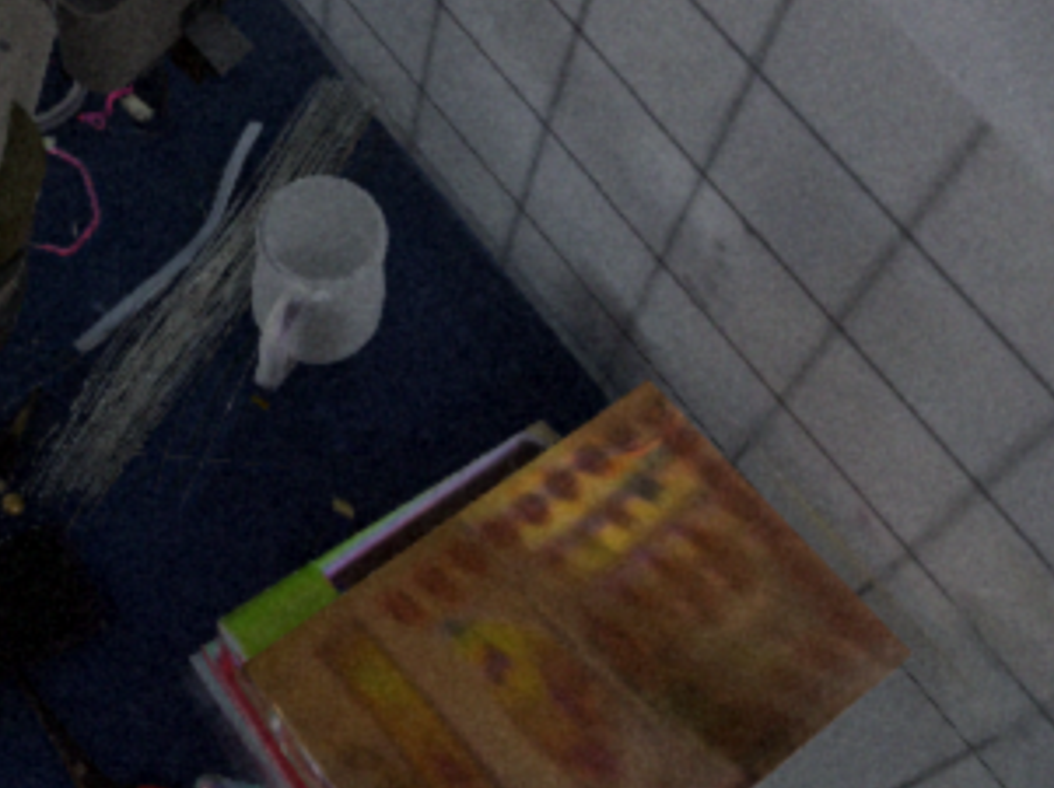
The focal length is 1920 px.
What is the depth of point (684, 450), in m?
1.07
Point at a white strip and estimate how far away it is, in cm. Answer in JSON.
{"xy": [141, 292], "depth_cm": 121.6}
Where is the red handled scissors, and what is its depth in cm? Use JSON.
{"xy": [103, 786], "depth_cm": 109.3}
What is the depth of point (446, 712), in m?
1.01
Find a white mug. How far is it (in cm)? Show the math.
Position in the image: (323, 299)
Opposite edges: (252, 281), (384, 281)
Apparent span = 384 − 252 = 132 px
Real span ≈ 7.9 cm
Distance = focal length × real span ÷ apparent span = 1920 × 7.9 ÷ 132 = 114.9 cm
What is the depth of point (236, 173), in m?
1.25
